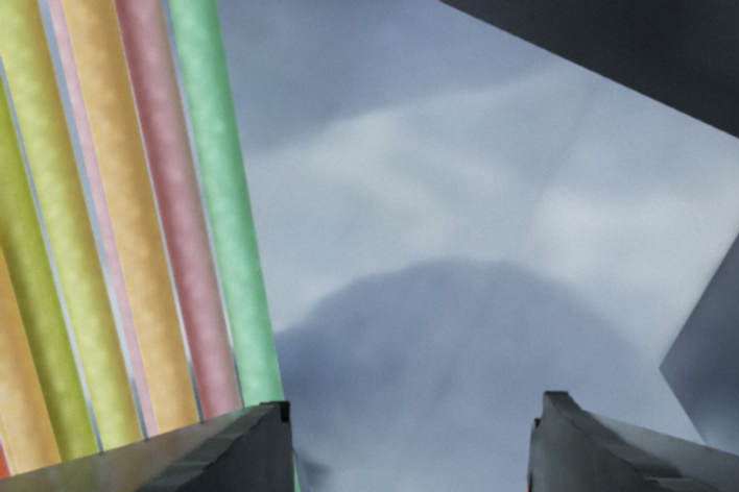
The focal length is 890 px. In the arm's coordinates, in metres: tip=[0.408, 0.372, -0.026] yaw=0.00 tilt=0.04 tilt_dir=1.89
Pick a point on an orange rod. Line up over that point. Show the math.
Orange rod: at (133, 248)
Going straight down, the gripper lands at: (413, 346)
Offset right in the image ≈ -0.037 m
Offset up in the image ≈ 0.018 m
Image right, in the arm's axes = (cos(yaw), sin(yaw)) = (cos(0.00), sin(0.00)) = (1.000, 0.000)
Image up, in the arm's axes = (-sin(yaw), cos(yaw)) = (0.000, 1.000)
Move = offset right × image right + offset up × image up = -0.037 × (1.000, 0.000) + 0.018 × (0.000, 1.000) = (-0.037, 0.018) m
New position = tip + move = (0.408, 0.372) + (-0.037, 0.018) = (0.371, 0.390) m
Length of the move = √((-0.037)² + 0.018²) = 0.041 m
Lined up to begin with (within 0.02 m)? 0.041 ≥ 0.02, so no
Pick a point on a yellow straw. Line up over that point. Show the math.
Yellow straw: at (65, 227)
Going straight down, the gripper lands at: (413, 346)
Offset right in the image ≈ -0.048 m
Offset up in the image ≈ 0.020 m
Image right, in the arm's axes = (cos(yaw), sin(yaw)) = (cos(0.00), sin(0.00)) = (1.000, 0.000)
Image up, in the arm's axes = (-sin(yaw), cos(yaw)) = (0.000, 1.000)
Move = offset right × image right + offset up × image up = -0.048 × (1.000, 0.000) + 0.020 × (0.000, 1.000) = (-0.048, 0.020) m
New position = tip + move = (0.408, 0.372) + (-0.048, 0.020) = (0.360, 0.392) m
Length of the move = √((-0.048)² + 0.020²) = 0.052 m
Lined up to begin with (within 0.02 m)? 0.052 ≥ 0.02, so no
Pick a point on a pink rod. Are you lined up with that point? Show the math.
Pink rod: at (184, 194)
Going straight down, the gripper lands at: (413, 346)
Offset right in the image ≈ -0.031 m
Offset up in the image ≈ 0.024 m
Image right, in the arm's axes = (cos(yaw), sin(yaw)) = (cos(0.00), sin(0.00)) = (1.000, 0.000)
Image up, in the arm's axes = (-sin(yaw), cos(yaw)) = (0.000, 1.000)
Move = offset right × image right + offset up × image up = -0.031 × (1.000, 0.000) + 0.024 × (0.000, 1.000) = (-0.031, 0.024) m
New position = tip + move = (0.408, 0.372) + (-0.031, 0.024) = (0.377, 0.396) m
Length of the move = √((-0.031)² + 0.024²) = 0.039 m
Lined up (within 0.02 m)? 0.039 ≥ 0.02, so no
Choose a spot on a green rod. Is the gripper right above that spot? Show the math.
Green rod: at (234, 223)
Going straight down, the gripper lands at: (413, 346)
Offset right in the image ≈ -0.024 m
Offset up in the image ≈ 0.020 m
Image right, in the arm's axes = (cos(yaw), sin(yaw)) = (cos(0.00), sin(0.00)) = (1.000, 0.000)
Image up, in the arm's axes = (-sin(yaw), cos(yaw)) = (0.000, 1.000)
Move = offset right × image right + offset up × image up = -0.024 × (1.000, 0.000) + 0.020 × (0.000, 1.000) = (-0.024, 0.020) m
New position = tip + move = (0.408, 0.372) + (-0.024, 0.020) = (0.384, 0.392) m
Length of the move = √((-0.024)² + 0.020²) = 0.031 m
Lined up (within 0.02 m)? 0.031 ≥ 0.02, so no
